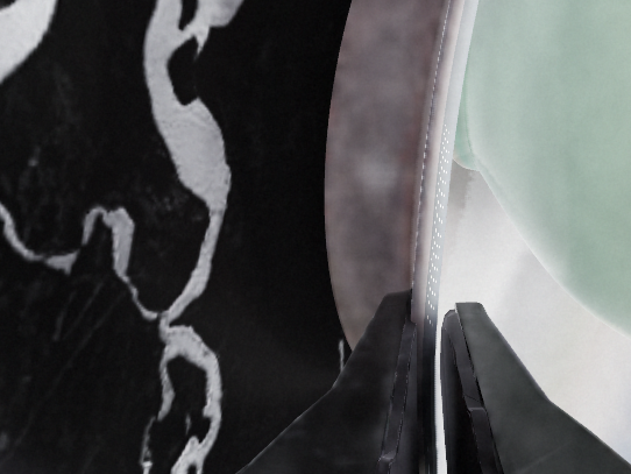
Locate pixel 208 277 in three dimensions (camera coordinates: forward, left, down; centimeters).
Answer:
(18.5, 1.8, 0.7)

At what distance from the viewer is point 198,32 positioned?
0.561 ft

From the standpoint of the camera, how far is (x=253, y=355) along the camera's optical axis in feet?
0.66

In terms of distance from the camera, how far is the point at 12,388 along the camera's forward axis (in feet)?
0.51

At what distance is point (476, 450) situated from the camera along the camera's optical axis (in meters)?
0.10

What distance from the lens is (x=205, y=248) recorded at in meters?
0.18

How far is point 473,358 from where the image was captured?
119 mm

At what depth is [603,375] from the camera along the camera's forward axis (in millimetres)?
274

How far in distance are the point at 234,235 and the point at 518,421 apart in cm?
9.6

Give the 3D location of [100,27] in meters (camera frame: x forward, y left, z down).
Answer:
(0.154, 0.030, -0.029)

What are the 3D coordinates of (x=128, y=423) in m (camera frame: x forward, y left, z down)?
(0.175, 0.030, 0.030)

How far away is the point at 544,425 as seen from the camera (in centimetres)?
9.8

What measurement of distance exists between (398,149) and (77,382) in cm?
6.0

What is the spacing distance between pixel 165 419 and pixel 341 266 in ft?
0.13

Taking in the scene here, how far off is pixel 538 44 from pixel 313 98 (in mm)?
43

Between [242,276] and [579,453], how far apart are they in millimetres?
108

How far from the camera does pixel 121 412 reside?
17.4 cm
